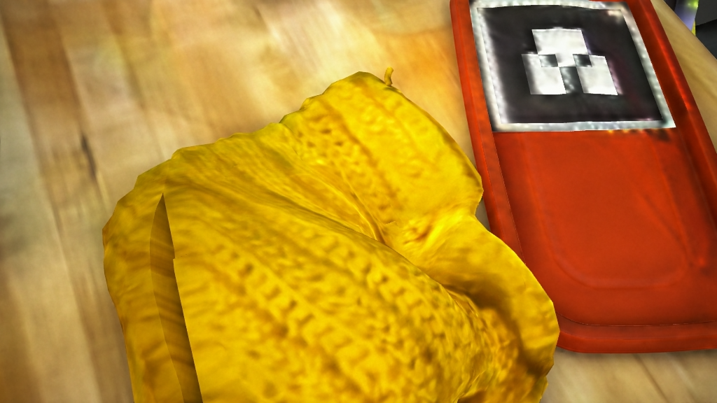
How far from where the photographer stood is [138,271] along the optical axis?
264mm

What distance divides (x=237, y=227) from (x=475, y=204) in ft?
0.331

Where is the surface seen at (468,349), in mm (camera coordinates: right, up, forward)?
(38, -51, 265)

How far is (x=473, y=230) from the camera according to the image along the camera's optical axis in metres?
0.298

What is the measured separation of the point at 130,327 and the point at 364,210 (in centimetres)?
11.9

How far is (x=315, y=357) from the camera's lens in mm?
243

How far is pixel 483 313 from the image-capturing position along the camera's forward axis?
0.287m

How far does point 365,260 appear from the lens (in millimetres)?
267

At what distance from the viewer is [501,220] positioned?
34.8cm

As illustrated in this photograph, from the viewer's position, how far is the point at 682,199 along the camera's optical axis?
37.5 cm

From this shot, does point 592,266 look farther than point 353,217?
Yes

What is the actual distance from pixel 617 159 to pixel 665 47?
0.264ft

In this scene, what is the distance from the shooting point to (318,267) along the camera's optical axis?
0.853 feet

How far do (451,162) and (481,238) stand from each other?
0.055m

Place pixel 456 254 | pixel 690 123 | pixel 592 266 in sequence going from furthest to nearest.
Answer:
1. pixel 690 123
2. pixel 592 266
3. pixel 456 254

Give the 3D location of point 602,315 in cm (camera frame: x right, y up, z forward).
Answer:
(10.6, -5.0, 33.5)

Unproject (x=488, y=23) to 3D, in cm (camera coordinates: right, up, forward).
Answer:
(7.3, 10.0, 43.3)

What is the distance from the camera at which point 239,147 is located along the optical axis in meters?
0.339

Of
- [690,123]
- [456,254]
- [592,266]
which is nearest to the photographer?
[456,254]

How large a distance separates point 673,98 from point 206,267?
0.899ft

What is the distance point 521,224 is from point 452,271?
0.247 ft

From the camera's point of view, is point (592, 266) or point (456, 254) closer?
point (456, 254)

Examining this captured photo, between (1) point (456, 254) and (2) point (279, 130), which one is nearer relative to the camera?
(1) point (456, 254)
